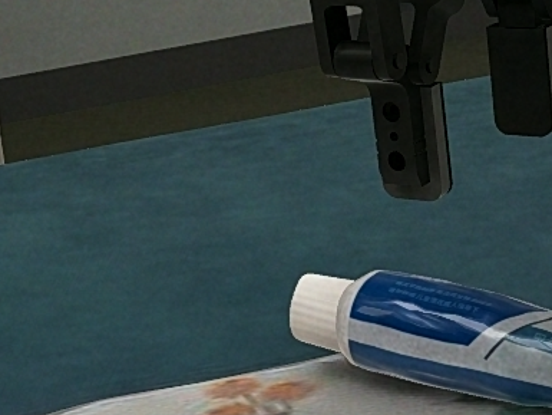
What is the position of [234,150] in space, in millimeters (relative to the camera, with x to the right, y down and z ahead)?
(-20, -28, 1165)

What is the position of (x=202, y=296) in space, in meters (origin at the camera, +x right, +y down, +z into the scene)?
(-0.029, 0.036, 0.959)

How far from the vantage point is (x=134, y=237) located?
104.6cm

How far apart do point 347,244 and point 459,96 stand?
23.2cm

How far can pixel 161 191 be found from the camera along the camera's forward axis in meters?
1.11

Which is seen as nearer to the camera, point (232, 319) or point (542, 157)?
point (232, 319)

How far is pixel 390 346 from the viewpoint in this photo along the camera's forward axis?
2.698 feet

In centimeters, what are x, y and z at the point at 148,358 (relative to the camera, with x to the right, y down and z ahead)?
(-4.8, 5.7, 89.7)

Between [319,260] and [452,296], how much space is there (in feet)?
0.56

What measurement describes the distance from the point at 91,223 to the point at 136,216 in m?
0.02

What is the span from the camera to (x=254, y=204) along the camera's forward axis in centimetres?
107.3

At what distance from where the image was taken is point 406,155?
0.74 meters

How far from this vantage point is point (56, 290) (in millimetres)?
987

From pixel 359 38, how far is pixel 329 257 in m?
0.26

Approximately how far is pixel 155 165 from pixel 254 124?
75 millimetres

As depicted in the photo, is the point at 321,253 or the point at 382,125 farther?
the point at 321,253

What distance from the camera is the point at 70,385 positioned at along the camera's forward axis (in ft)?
2.88

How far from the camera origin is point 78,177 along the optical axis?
1150mm

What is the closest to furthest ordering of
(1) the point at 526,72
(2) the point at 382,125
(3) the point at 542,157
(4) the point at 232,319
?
(2) the point at 382,125, (1) the point at 526,72, (4) the point at 232,319, (3) the point at 542,157

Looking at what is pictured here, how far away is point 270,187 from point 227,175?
0.03m

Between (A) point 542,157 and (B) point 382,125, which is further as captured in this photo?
(A) point 542,157

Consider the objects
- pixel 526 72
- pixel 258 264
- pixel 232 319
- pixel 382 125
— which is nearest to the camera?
pixel 382 125

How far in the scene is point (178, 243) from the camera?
1030 millimetres
